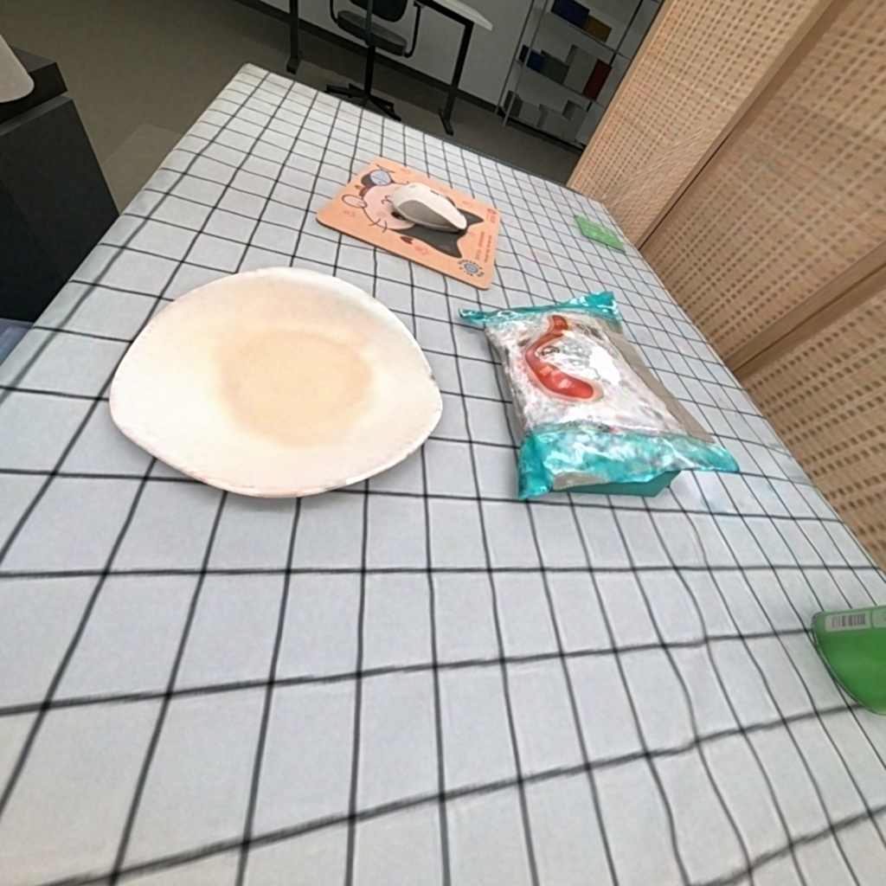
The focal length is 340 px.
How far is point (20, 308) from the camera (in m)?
0.388
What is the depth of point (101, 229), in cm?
41.1
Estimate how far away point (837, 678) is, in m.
0.248
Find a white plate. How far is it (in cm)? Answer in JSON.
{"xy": [195, 398], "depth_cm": 20.5}
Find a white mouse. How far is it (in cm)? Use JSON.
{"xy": [439, 214], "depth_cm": 41.8}
